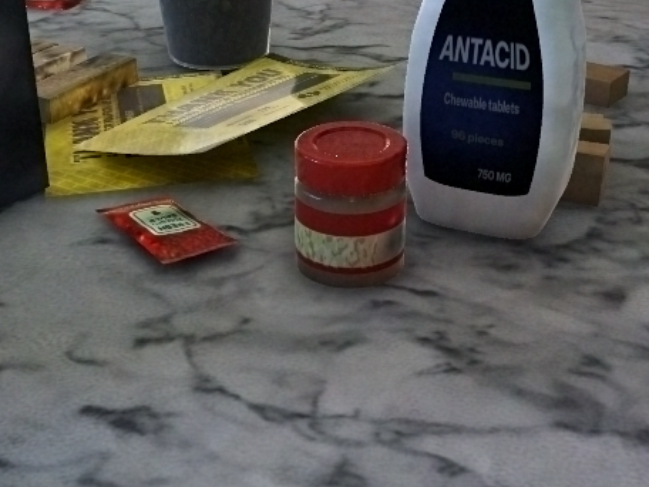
Camera distance of the yellow envelope at (x=209, y=104)? I need it in centimetres. A rough figure will do. 60 cm
Which has the larger distance to the camera, the wooden block at (x=90, y=74) or pixel (x=555, y=79)? the wooden block at (x=90, y=74)
Looking at this photo, what's the depth of pixel (x=218, y=305)? I need it in centimetres. A rough figure will do. 45 cm
Checking: how far is the red sachet at (x=172, y=228) from my camera right now? I need it in centimetres. A rough figure will do. 49 cm
Would you say pixel (x=39, y=247) or pixel (x=525, y=437) is farther from the camera? pixel (x=39, y=247)
How far from the red jar at (x=360, y=245) is the white bottle at (x=476, y=30)? I need it in centimetres. A rough figure will do. 10 cm
which is deeper pixel (x=572, y=249) or pixel (x=222, y=362) pixel (x=572, y=249)
How far is pixel (x=478, y=114) from me, looking through this camera? I need it in centimetres. A rough figure will do. 47 cm
